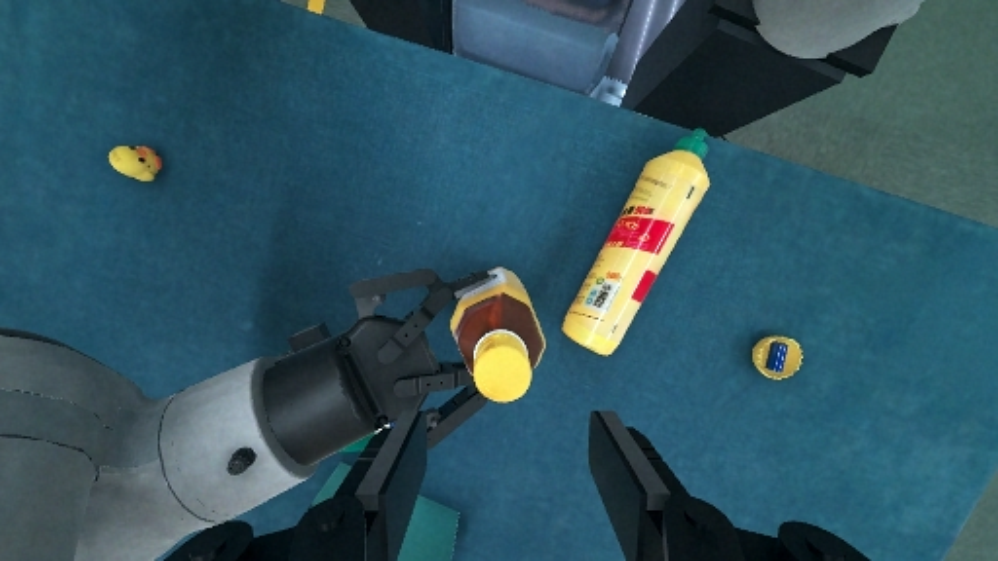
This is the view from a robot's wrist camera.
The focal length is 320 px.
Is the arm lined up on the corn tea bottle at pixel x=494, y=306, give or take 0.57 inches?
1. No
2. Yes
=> 1
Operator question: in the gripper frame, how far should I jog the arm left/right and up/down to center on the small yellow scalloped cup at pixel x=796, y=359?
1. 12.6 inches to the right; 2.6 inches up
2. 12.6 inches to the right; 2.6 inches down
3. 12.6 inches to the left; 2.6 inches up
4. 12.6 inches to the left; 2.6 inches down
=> 2
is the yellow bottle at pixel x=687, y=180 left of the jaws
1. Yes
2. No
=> 2
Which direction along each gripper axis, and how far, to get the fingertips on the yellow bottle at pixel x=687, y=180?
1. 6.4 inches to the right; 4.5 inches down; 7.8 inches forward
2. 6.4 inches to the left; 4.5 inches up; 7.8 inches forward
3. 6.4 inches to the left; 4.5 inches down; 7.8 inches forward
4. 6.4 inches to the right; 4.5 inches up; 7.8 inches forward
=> 4
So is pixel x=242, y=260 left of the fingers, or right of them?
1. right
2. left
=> 2
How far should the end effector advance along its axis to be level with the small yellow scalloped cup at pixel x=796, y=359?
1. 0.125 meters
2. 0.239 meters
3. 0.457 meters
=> 2
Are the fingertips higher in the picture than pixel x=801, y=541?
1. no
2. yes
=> 2
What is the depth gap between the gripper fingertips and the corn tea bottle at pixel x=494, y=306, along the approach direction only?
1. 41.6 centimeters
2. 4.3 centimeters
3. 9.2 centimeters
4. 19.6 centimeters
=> 3
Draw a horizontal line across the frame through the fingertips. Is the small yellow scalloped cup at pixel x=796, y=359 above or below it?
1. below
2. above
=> 2
